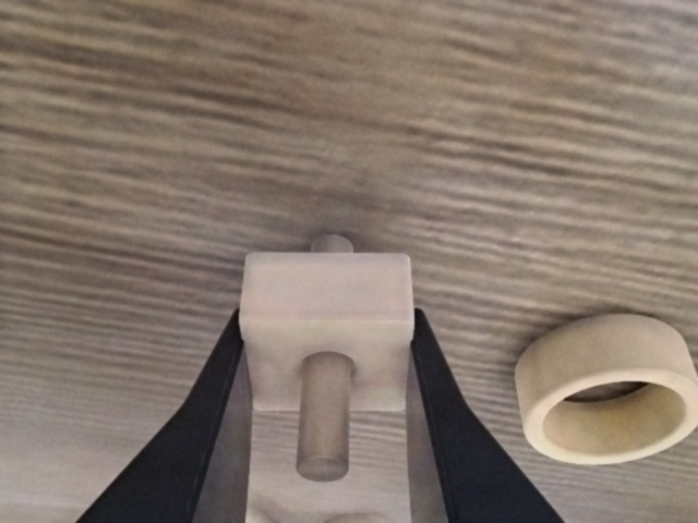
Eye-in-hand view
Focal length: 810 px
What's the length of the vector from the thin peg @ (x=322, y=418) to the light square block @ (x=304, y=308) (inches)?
0.7 inches
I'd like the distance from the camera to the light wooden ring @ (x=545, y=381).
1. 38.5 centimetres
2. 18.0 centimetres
2
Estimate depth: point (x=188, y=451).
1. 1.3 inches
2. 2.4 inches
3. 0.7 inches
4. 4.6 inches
4
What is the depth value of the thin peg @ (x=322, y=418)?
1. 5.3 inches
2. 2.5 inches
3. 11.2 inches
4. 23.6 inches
1
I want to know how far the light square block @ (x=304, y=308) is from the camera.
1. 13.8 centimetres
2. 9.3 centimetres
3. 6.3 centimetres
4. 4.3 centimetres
1
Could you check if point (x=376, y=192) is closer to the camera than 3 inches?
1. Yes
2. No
2
